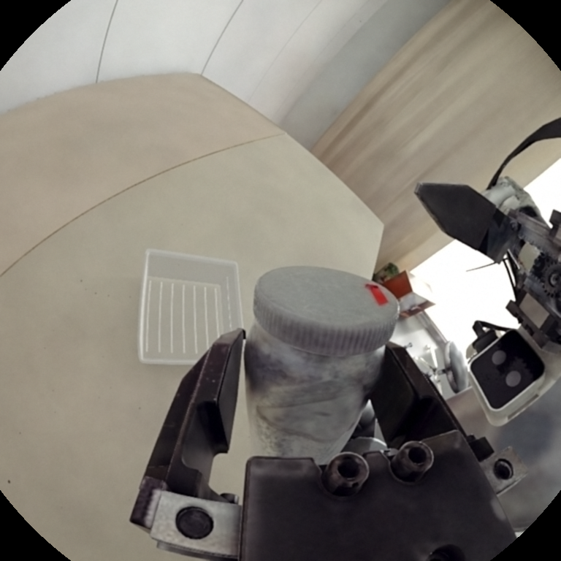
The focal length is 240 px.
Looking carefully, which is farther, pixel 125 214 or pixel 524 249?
pixel 125 214

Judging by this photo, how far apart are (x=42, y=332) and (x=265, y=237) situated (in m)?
0.32

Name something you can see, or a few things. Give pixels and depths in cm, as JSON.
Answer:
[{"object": "translucent box", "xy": [169, 285], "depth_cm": 24.4}]

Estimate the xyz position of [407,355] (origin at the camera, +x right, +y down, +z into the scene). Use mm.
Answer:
(43, 26, 72)

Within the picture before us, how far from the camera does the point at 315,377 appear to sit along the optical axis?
0.06 metres

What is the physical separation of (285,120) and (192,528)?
198.8 cm

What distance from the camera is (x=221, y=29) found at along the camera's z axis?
17.79 inches

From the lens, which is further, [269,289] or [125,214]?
[125,214]

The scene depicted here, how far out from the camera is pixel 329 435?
79 mm

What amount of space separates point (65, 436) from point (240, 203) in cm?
38.0

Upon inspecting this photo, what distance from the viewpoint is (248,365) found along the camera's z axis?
80 mm

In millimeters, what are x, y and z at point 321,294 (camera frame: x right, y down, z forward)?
(13, 4, 74)

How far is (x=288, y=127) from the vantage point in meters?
1.59

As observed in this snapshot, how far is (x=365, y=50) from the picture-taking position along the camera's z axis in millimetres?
984

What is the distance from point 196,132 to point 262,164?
15.2 cm

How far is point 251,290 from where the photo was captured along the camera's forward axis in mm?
303

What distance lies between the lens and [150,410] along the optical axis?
178 millimetres

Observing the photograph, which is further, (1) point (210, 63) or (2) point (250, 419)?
(1) point (210, 63)
